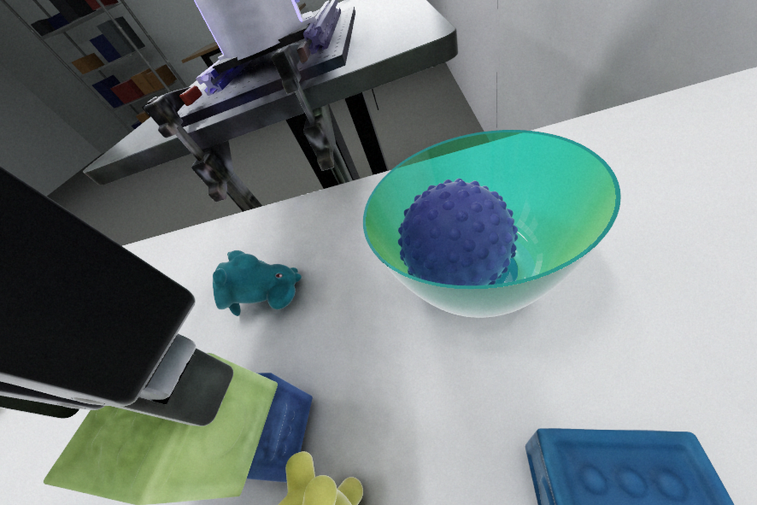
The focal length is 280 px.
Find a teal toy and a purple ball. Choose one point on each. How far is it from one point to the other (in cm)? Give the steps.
Teal toy: pixel (240, 279), depth ≈ 25.8 cm
Purple ball: pixel (470, 217), depth ≈ 17.0 cm
Difference in the image plane ≈ 19.3 cm
Depth difference = 25.8 − 17.0 = 8.8 cm
Total distance = √(difference in the image plane² + depth difference²) = √(19.3² + 8.8²) = 21.2 cm
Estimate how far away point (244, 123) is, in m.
0.390
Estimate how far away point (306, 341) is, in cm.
24.8
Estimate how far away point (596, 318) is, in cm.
19.1
